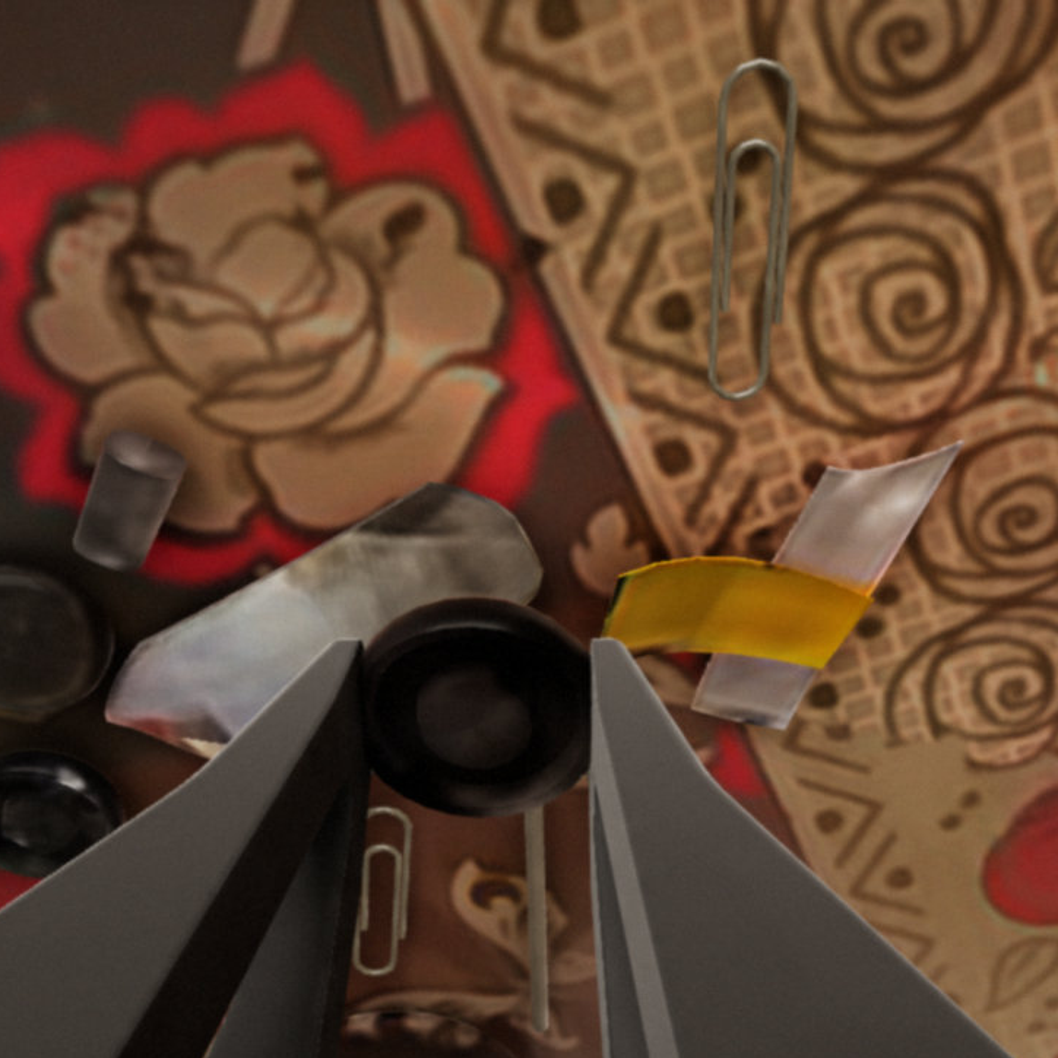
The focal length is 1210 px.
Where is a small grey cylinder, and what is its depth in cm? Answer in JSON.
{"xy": [123, 500], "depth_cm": 16.7}
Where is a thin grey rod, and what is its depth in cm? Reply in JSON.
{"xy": [534, 900], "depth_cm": 22.3}
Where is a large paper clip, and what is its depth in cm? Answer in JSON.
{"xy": [773, 66], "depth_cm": 14.5}
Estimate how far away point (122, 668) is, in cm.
19.1
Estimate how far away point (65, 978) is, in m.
0.068
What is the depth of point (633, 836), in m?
0.084
